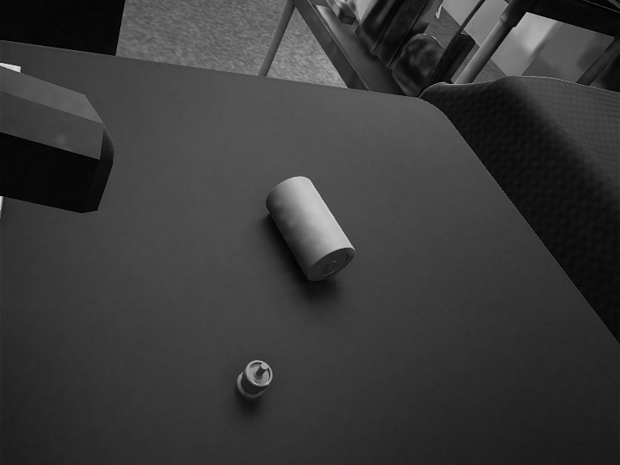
the small gray cylinder at [258, 381] real width = 0.5 in
the thick gray cylinder at [302, 232] real width = 1.3 in
real length of the thick gray cylinder at [302, 232] = 2.6 in
measured depth of the small gray cylinder at [258, 381] = 9.6 in
